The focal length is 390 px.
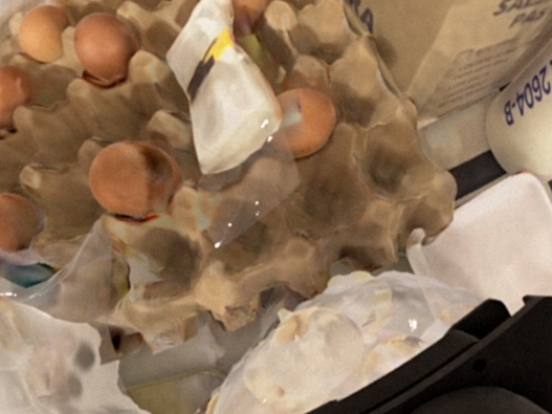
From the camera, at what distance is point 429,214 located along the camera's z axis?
0.231m

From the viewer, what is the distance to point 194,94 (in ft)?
0.727

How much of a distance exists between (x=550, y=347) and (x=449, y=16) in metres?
0.144

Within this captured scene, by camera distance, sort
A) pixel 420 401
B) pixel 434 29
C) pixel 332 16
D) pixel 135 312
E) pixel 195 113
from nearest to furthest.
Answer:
1. pixel 420 401
2. pixel 434 29
3. pixel 135 312
4. pixel 195 113
5. pixel 332 16

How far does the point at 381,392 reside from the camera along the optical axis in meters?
0.115

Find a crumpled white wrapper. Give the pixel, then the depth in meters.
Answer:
[239, 179], 0.193 meters

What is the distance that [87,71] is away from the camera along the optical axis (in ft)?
0.795

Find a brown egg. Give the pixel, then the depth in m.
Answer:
(17,84), 0.218 m

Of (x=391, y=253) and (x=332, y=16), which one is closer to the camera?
(x=391, y=253)

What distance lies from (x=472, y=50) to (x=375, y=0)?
0.066m

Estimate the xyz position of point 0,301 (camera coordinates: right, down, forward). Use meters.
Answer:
(-0.111, 0.043, 0.131)

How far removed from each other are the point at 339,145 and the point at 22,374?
0.653 ft

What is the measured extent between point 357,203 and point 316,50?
5.16 inches

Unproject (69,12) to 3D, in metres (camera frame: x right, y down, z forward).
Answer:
(-0.165, -0.150, 0.253)

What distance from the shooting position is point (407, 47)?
0.201 metres

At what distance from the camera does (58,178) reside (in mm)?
226

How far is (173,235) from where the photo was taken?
25.2cm

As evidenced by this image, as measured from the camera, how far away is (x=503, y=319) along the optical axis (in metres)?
0.121

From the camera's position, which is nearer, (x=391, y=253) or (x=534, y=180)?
(x=391, y=253)
